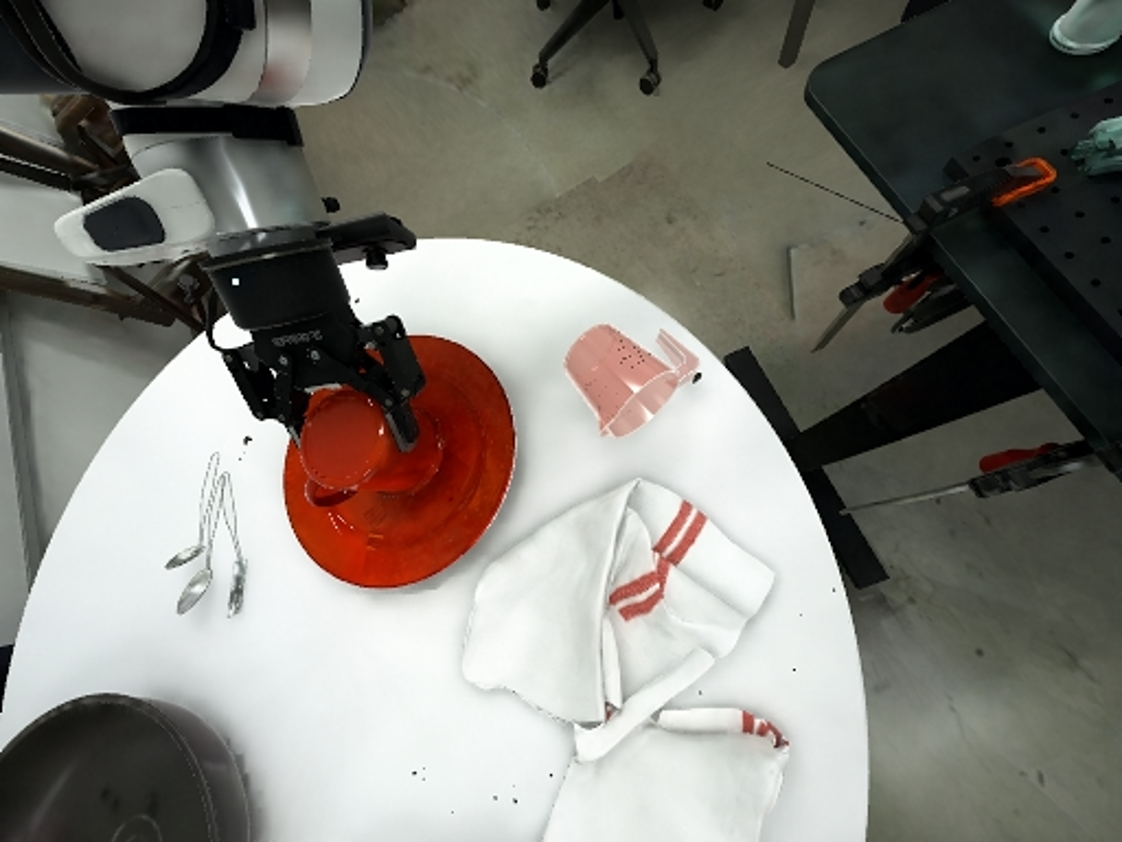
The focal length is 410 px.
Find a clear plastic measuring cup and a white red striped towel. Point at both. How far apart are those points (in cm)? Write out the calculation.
Clear plastic measuring cup: pixel (636, 376), depth ≈ 33.3 cm
White red striped towel: pixel (671, 608), depth ≈ 32.1 cm
Offset across the image ≈ 18.6 cm
Depth offset = 33.3 − 32.1 = 1.2 cm
Distance = √(offset across the image² + depth offset²) = √(18.6² + 1.2²) = 18.6 cm
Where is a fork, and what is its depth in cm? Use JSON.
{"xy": [229, 503], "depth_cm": 47.1}
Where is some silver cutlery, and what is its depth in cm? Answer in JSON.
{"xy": [180, 555], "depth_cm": 45.8}
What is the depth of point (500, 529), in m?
0.405
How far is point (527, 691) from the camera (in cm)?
35.2
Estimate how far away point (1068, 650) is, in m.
0.849
